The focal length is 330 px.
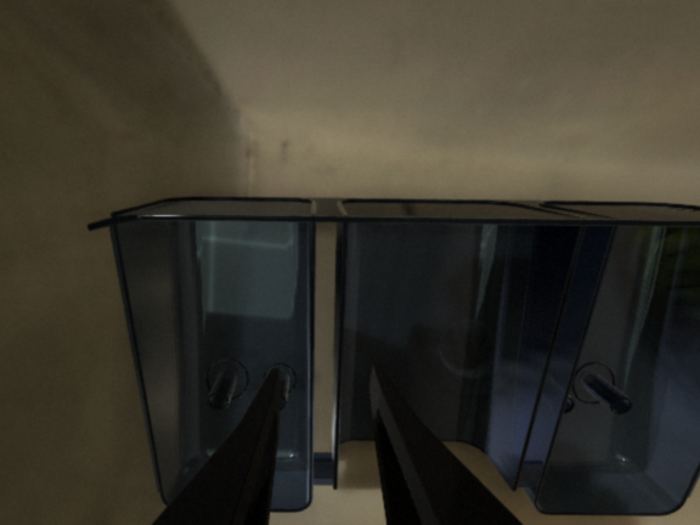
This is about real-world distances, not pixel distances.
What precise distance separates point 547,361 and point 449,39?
0.137 metres

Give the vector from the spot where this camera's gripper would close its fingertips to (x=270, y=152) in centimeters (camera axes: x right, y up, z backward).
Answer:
(-3.8, 11.0, -6.1)

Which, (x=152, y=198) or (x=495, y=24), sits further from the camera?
(x=152, y=198)

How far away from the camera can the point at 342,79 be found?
157mm

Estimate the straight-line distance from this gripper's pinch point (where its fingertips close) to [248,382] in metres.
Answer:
0.065

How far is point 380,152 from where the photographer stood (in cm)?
19.5

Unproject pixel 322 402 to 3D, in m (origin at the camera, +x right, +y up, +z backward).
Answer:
(-0.018, -0.081, -0.188)

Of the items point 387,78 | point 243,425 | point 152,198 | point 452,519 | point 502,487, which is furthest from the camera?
point 502,487

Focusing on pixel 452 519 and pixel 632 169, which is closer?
pixel 452 519

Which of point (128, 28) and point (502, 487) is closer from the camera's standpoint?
point (128, 28)

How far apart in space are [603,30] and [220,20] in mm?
152

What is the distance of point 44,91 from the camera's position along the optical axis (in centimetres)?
12.9

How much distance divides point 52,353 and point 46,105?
113 mm

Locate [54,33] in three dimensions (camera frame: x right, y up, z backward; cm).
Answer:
(-12.7, 9.8, -12.6)

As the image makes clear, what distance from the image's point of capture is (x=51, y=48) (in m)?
0.128

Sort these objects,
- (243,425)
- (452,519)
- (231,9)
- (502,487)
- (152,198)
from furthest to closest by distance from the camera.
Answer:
(502,487) → (152,198) → (231,9) → (243,425) → (452,519)

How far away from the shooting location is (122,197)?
168 mm

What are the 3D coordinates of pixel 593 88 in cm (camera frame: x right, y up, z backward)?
(11.1, 8.2, -16.6)

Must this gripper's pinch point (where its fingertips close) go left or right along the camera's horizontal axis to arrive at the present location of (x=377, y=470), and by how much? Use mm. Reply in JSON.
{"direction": "right", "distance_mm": 24}

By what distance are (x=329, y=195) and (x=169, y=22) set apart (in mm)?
107

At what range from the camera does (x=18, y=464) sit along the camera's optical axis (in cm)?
12.6

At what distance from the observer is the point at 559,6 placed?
13.0 centimetres

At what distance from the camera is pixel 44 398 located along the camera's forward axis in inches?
5.30

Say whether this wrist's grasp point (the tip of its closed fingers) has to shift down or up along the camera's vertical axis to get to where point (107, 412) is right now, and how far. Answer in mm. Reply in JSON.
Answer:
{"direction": "down", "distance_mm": 37}

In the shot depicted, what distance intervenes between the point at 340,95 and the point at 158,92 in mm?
95

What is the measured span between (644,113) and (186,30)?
22.3 centimetres

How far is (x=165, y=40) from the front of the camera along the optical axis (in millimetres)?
135
